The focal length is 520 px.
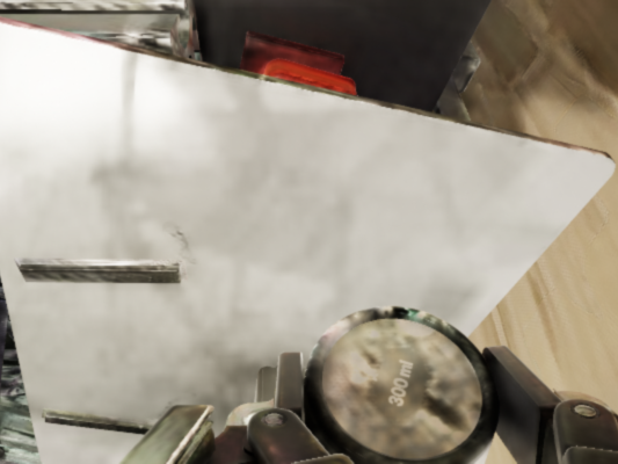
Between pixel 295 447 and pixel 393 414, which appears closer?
pixel 295 447

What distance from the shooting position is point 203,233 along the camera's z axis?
0.19 meters

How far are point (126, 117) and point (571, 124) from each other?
25.82 inches

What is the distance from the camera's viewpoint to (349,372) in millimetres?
157

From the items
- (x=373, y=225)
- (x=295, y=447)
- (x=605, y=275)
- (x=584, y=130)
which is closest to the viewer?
(x=295, y=447)

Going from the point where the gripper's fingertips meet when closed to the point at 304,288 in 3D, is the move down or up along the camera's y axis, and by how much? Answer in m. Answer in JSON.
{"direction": "up", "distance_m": 0.022}

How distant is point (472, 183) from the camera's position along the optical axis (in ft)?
0.58

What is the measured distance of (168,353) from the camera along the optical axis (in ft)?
0.80

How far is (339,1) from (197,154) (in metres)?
0.08

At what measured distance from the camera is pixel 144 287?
0.21 meters

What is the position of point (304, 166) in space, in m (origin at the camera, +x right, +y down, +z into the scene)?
(-0.002, -0.021, 0.166)

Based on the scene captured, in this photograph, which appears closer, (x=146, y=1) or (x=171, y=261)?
(x=146, y=1)

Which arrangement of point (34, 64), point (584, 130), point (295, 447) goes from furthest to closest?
1. point (584, 130)
2. point (34, 64)
3. point (295, 447)

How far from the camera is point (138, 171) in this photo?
164mm

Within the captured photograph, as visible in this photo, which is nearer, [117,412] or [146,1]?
[146,1]

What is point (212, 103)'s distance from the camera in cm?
14.8

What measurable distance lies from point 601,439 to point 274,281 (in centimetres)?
12.7

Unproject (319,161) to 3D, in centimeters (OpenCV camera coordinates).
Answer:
(0.3, -2.2, 16.5)

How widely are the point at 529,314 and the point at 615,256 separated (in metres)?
0.14

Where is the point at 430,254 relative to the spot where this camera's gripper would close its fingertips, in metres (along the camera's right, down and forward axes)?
(0.021, -0.036, 0.035)

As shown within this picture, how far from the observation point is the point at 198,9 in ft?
0.62

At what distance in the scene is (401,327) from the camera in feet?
0.56

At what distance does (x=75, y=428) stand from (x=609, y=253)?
0.54 meters

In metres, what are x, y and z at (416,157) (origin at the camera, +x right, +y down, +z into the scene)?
(0.034, -0.024, 0.166)

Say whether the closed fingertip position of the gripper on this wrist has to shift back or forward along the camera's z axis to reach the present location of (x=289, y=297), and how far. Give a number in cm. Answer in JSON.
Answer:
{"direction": "forward", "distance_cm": 5.0}

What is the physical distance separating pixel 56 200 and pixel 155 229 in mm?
33

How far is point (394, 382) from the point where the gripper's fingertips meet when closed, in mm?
11
